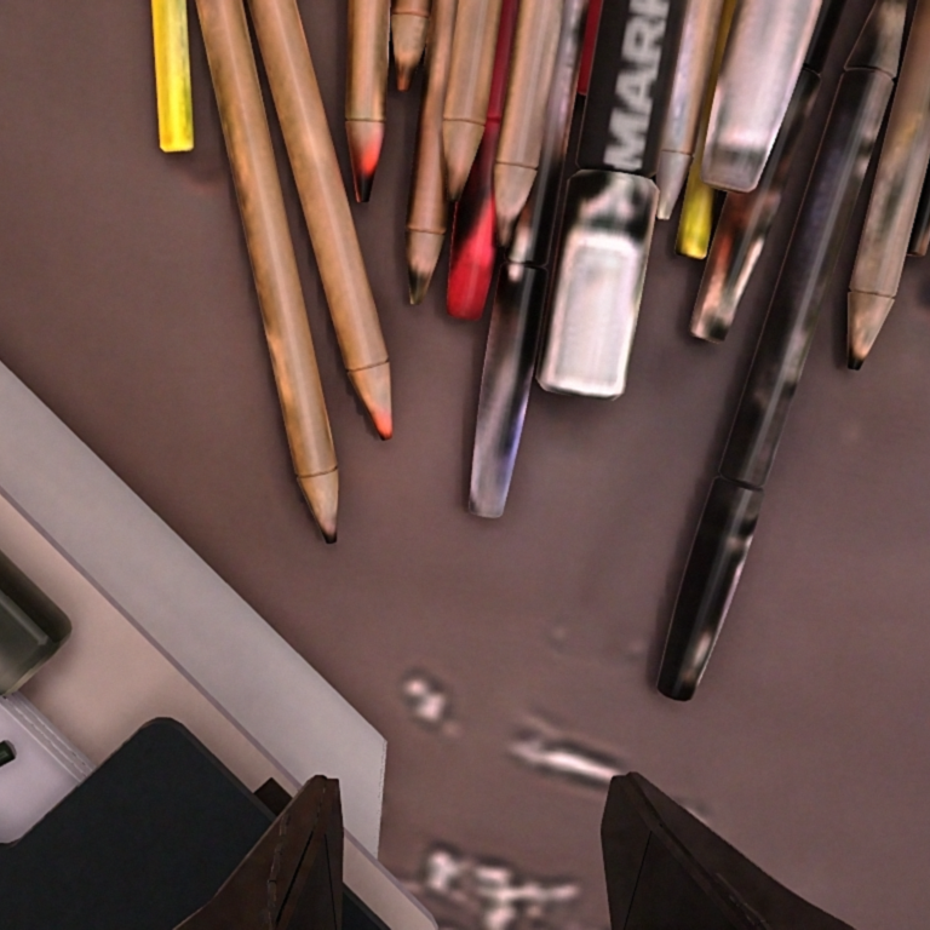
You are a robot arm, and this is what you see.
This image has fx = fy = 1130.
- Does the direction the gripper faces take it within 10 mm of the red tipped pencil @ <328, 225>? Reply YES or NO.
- NO.
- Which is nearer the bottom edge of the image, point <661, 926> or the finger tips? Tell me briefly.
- Point <661, 926> is closer to the bottom edge than the finger tips.
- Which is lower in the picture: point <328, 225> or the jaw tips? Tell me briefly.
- The jaw tips are lower in the picture.
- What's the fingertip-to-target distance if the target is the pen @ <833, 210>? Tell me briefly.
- Around 145 mm to the pen @ <833, 210>.
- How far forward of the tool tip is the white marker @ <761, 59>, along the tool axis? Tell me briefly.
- Approx. 131 mm.
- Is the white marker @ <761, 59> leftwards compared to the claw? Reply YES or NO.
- NO.
